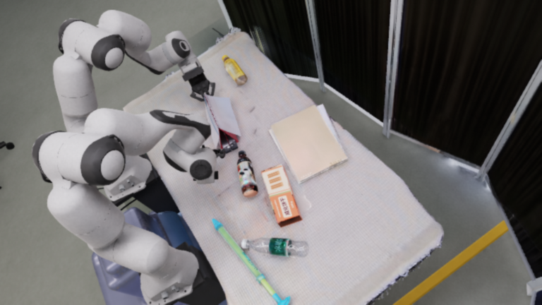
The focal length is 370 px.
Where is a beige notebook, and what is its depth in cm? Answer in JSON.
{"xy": [308, 133], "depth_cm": 147.0}
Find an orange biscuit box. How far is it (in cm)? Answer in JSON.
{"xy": [280, 180], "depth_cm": 137.7}
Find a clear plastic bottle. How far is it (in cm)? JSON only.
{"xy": [259, 246], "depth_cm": 125.3}
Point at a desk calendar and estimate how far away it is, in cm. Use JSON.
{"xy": [227, 121], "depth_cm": 152.0}
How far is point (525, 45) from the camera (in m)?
1.213
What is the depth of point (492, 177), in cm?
180.2
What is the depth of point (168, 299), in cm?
127.0
